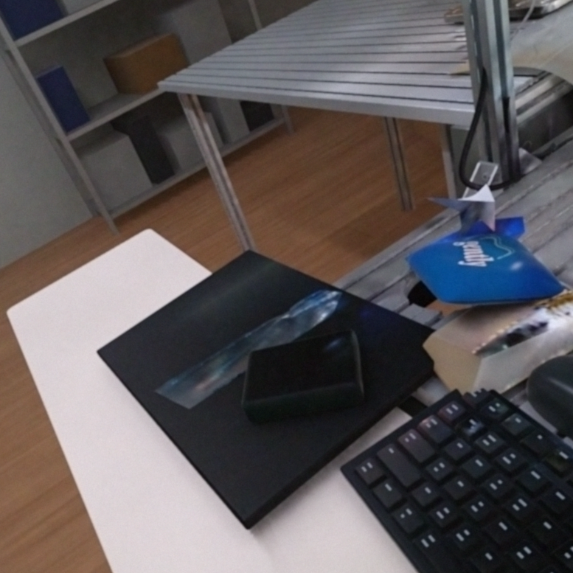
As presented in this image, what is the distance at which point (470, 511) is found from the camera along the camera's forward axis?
0.35 m

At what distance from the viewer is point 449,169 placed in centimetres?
87.5

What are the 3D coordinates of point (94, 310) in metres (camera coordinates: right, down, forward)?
(-0.279, 0.036, 0.798)

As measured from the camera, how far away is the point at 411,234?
0.67 meters

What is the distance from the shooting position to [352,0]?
1639mm

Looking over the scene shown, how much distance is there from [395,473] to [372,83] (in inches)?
29.44

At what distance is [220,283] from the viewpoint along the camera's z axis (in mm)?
683

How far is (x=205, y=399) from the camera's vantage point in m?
0.51

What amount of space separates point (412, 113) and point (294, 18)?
1.07 metres

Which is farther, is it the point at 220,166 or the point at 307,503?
the point at 220,166

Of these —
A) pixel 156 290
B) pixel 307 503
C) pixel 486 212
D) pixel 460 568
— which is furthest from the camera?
pixel 156 290

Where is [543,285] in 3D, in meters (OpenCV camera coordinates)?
(0.197, 0.001, 0.449)

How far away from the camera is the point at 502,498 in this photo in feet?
1.14

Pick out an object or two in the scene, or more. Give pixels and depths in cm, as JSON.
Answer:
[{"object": "laptop", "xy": [256, 465], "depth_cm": 42.7}, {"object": "small black box", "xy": [298, 364], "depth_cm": 47.5}]

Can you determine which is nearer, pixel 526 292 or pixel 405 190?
pixel 526 292

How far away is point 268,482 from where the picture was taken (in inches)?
16.13

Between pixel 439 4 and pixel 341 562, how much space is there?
119.5 centimetres

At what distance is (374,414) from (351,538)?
0.10m
